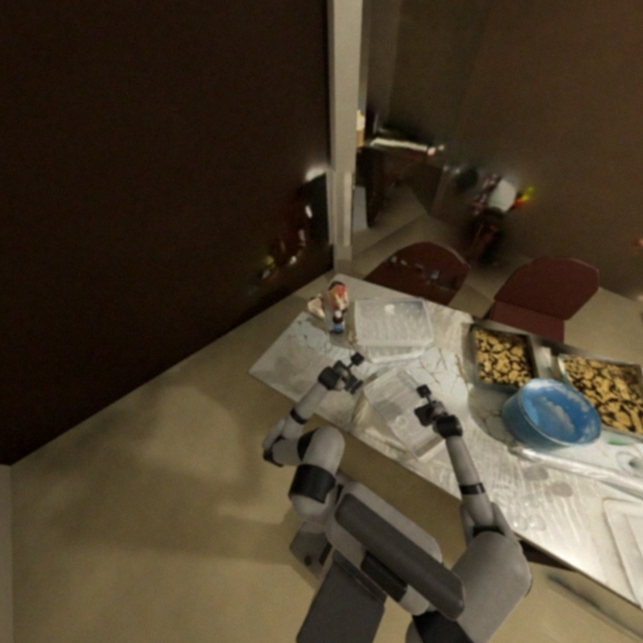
How far does the camera sit from the blue bucket located at column 567, row 412, in m?
Answer: 1.007
Tell me how far into the scene point column 305, row 523 sits, measured from the camera. [m]
Answer: 1.304
Estimate the camera's range to the rectangular tray located at column 626, row 404. [m]
Answer: 1.056
Work out whether point column 441, row 261 or point column 438, row 445 is the more distant one.
Answer: point column 441, row 261
the depth at point column 482, row 372, in m?
Answer: 1.183
Which sits further from the lens, point column 548, row 425 or point column 303, row 528?
Answer: point column 303, row 528
how far away is the rectangular tray located at column 626, row 404 from the blue bucket located at column 567, row 412
[m]
Answer: 0.294
how about point column 320, row 304, is it farther than 3 m from the camera
Answer: no
